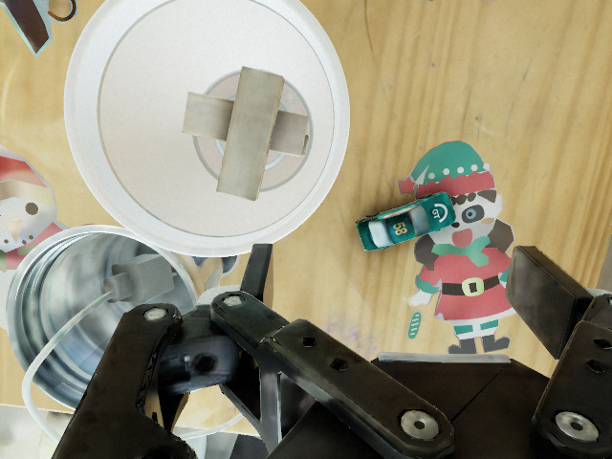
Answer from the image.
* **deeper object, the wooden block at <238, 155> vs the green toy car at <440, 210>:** The green toy car.
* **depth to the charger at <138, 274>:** 281 mm.
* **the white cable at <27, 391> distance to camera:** 214 mm.
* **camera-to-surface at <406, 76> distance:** 303 mm.
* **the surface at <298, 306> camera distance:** 335 mm.
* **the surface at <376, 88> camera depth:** 305 mm.
